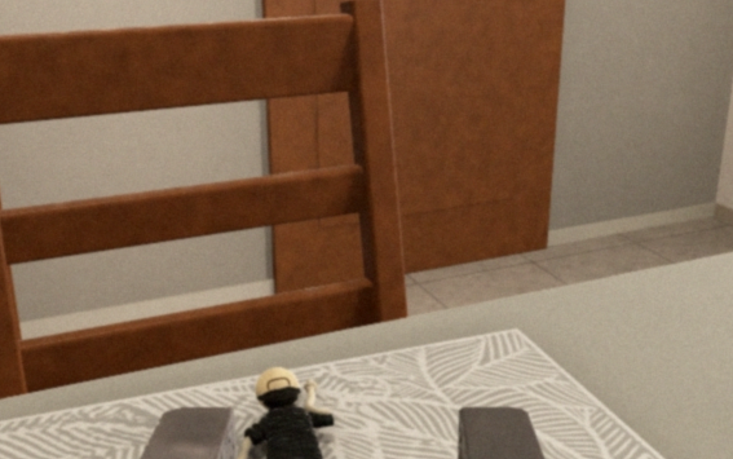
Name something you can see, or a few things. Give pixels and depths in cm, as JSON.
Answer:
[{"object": "rope doll", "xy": [297, 440], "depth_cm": 49.1}]

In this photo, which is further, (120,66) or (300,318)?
(300,318)

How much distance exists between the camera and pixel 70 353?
0.828 m

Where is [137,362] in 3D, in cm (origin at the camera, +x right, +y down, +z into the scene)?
(-20.2, 11.8, 85.6)

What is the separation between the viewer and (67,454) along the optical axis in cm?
50.9

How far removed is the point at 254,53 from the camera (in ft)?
2.804

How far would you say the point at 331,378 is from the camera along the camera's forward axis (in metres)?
0.582

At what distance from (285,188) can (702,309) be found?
15.23 inches

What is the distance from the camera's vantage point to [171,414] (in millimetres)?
99

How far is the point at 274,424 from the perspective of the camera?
504 millimetres

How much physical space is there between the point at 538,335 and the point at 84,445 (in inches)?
11.57

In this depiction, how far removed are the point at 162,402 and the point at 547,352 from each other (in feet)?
0.792

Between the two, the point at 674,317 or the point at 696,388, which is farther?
the point at 674,317

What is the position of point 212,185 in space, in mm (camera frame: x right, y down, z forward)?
(-136, -39, 860)

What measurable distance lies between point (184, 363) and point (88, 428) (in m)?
0.084

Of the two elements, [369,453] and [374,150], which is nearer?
[369,453]

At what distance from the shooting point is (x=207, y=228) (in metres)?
0.865

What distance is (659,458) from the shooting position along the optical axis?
0.502m
